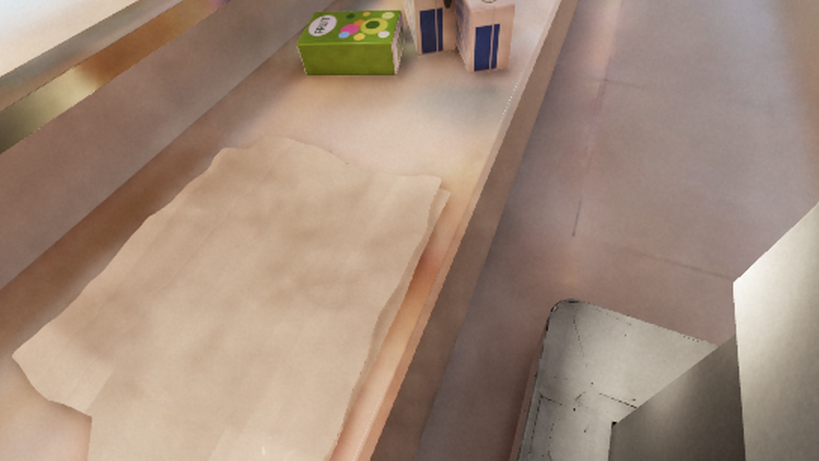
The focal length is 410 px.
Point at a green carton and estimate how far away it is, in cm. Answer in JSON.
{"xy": [365, 41], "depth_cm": 37.2}
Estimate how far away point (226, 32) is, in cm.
37.7
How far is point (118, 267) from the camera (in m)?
0.263
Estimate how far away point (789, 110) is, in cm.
143.4
